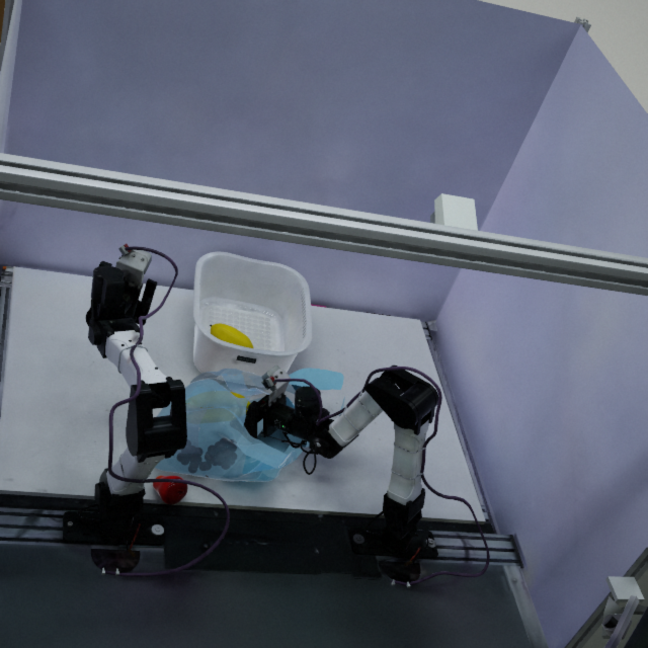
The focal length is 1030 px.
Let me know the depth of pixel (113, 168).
7.9 ft
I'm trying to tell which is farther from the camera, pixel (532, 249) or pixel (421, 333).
pixel (421, 333)
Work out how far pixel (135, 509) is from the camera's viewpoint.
6.6 ft
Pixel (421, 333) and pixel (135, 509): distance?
3.6 ft
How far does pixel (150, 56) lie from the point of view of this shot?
7.3 ft
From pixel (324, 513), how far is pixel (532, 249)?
3.4 ft
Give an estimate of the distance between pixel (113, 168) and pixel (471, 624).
4.3 ft
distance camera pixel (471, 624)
7.1 ft
